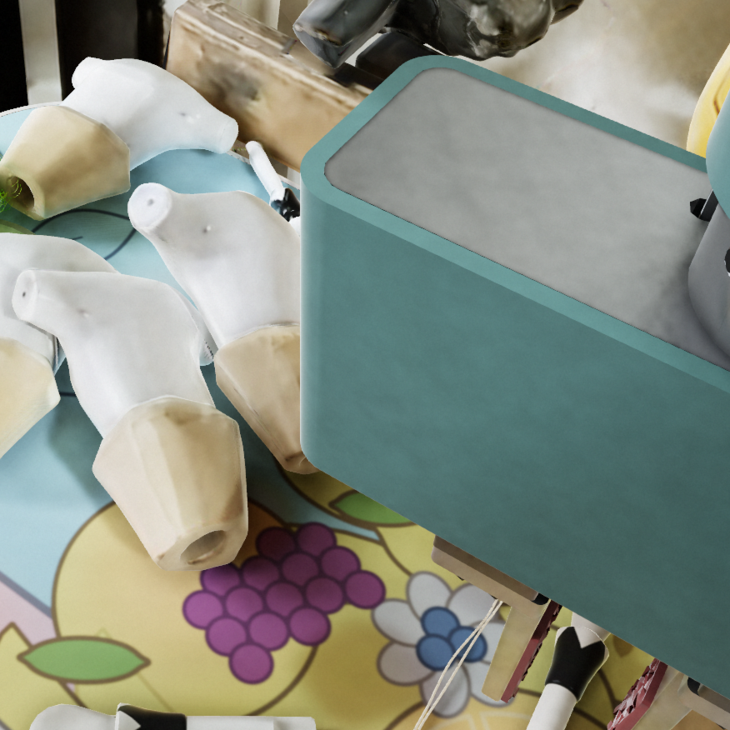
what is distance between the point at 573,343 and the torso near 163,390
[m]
0.191
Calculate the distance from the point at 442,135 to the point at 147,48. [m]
0.426
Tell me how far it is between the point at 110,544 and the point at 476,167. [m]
0.207
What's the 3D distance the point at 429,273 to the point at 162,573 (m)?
0.196
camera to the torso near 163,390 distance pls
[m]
0.305
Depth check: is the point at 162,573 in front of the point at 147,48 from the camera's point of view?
Yes.
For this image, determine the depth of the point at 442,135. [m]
0.158
